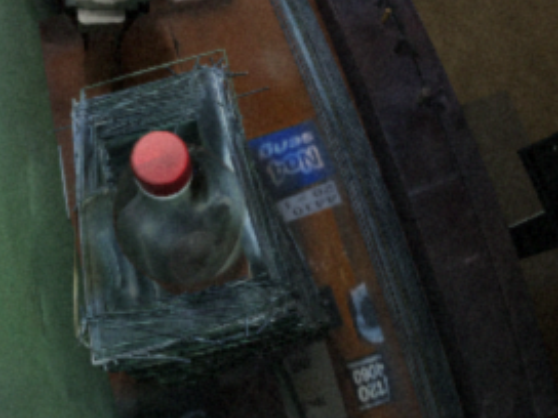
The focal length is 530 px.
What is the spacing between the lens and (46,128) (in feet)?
1.852

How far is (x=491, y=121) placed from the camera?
1.306 meters

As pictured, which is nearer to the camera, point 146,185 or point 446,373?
point 146,185

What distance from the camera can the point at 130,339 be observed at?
345mm

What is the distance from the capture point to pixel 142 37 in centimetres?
63.8

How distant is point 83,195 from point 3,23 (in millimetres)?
235

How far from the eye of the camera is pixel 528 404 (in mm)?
519

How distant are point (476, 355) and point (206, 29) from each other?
1.648 ft

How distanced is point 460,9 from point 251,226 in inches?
73.38

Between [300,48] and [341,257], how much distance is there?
26.4 centimetres

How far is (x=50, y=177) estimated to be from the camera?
0.535 m

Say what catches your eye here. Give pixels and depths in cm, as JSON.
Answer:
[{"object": "long dark purplish-grey beam", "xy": [419, 107], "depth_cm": 58.3}]

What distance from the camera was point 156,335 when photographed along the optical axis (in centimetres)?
34.5

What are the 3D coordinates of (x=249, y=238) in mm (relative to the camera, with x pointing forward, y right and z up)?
(366, -20, -20)

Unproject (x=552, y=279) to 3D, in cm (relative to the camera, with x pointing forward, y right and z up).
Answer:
(122.3, 68.7, -19.2)

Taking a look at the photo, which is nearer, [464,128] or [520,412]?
[520,412]

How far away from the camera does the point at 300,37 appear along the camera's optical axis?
64.8cm
